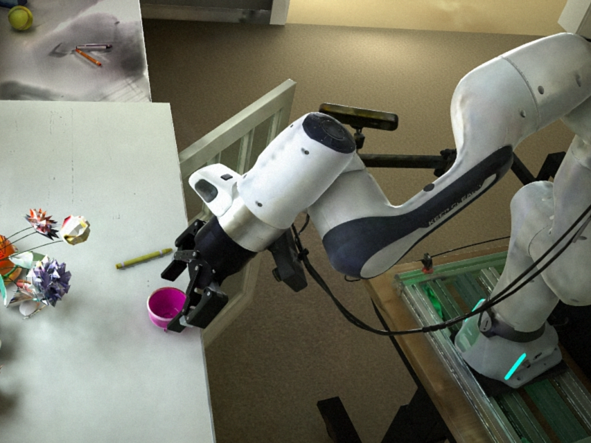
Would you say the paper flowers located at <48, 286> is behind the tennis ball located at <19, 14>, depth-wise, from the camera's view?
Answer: no
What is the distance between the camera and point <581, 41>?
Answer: 82.6 centimeters.
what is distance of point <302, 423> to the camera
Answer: It's 206.7 centimeters away.
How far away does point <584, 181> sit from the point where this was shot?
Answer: Roughly 102.2 centimeters.
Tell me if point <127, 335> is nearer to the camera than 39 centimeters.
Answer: no
